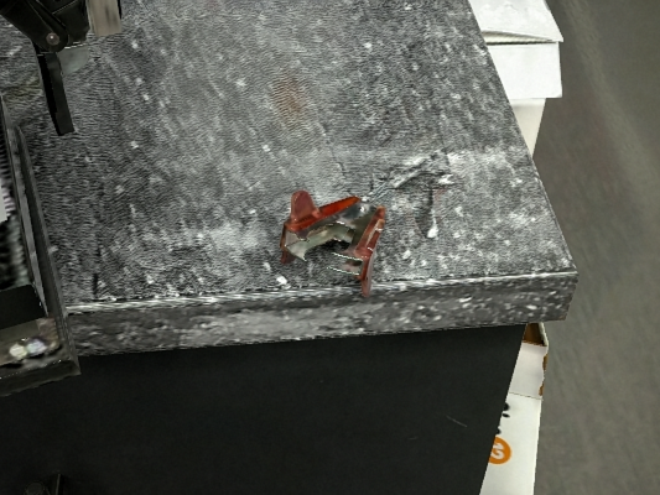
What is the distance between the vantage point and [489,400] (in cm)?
51.4

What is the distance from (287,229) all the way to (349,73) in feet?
0.543

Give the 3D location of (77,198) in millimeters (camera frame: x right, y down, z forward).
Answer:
(-130, -25, 445)

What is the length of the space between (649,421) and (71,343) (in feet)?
3.887

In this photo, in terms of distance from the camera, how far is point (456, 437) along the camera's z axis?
1.774ft

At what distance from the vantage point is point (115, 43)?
54.2cm

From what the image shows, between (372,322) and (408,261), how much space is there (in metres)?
0.035

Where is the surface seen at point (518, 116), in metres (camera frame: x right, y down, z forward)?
(0.318, -0.221, 1.462)

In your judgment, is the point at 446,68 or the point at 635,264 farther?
the point at 635,264

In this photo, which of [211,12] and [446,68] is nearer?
[446,68]

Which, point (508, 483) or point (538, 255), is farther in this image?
point (508, 483)

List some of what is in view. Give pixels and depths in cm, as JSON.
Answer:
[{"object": "black stapler", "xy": [24, 318], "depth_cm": 33.8}, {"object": "dark red staple remover", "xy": [301, 225], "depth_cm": 39.3}]

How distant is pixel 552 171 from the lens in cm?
176.6

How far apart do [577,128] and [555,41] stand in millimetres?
547

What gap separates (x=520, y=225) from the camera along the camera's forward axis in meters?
0.434

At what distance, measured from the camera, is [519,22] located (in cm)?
137.2

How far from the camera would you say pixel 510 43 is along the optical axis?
4.426 feet

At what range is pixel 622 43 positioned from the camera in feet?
6.850
